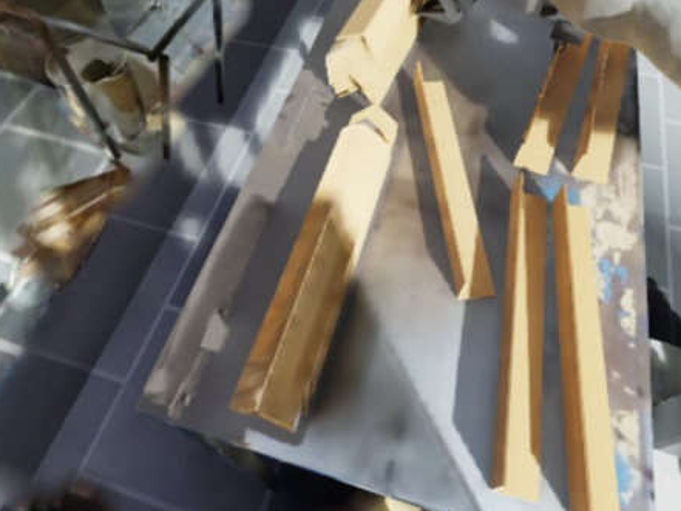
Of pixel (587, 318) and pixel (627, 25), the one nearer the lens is pixel (627, 25).
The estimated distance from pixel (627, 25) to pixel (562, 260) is 0.272 m.
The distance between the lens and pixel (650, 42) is 0.444 m.
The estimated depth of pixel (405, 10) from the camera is 0.717 m.
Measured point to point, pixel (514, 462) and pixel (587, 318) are 0.193 m apart.
